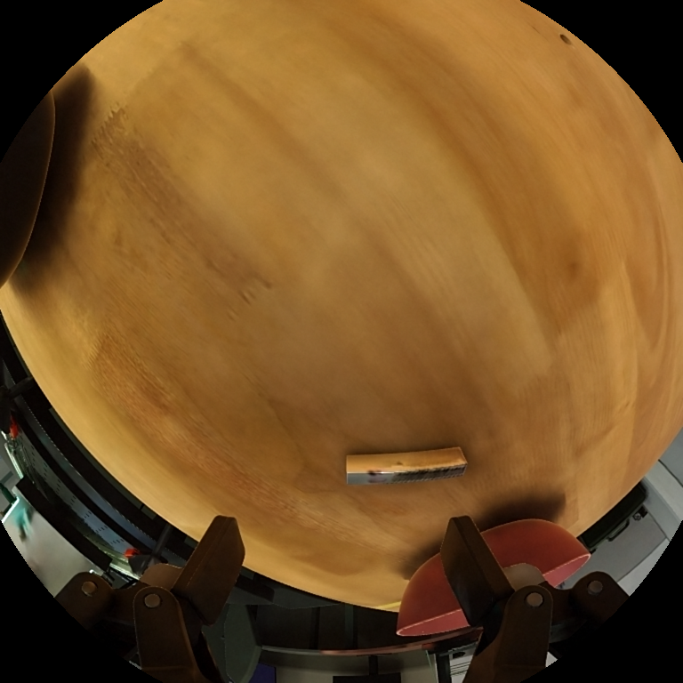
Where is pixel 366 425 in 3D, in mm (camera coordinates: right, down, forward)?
(11, 37, 113)

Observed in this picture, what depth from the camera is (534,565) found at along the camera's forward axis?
0.287ft

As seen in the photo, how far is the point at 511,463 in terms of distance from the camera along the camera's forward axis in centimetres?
12.5

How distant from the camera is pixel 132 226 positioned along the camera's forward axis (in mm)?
82

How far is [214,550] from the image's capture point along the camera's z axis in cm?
5.3

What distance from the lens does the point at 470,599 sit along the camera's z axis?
43 millimetres

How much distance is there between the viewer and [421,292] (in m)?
0.092

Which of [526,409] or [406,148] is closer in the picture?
[406,148]

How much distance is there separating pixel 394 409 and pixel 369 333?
0.037 meters

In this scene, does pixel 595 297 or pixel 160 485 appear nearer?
pixel 595 297

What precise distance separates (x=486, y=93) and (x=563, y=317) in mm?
104

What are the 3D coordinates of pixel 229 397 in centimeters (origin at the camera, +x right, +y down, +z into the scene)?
(-5.0, 2.5, 10.9)

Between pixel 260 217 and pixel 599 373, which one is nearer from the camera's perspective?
pixel 260 217

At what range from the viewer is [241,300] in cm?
9.4

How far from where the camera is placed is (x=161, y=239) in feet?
0.279

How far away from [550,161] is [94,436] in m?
0.317

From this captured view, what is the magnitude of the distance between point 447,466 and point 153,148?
192 millimetres
